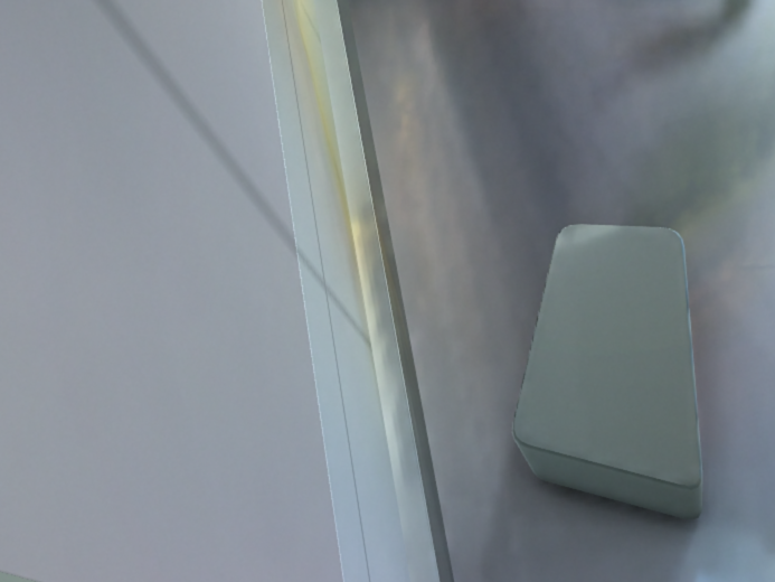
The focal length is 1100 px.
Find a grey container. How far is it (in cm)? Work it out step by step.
Location: (632, 300)
Edge pixels: (607, 225), (607, 498)
Span in pixels = 498 - 225 = 273 px
Physical span ≈ 13.2 cm
Distance = focal length · physical span / span in pixels = 1100 · 13.2 / 273 = 53.2 cm
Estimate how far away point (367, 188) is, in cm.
60.7
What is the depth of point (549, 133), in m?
0.638
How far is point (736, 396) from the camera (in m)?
0.558
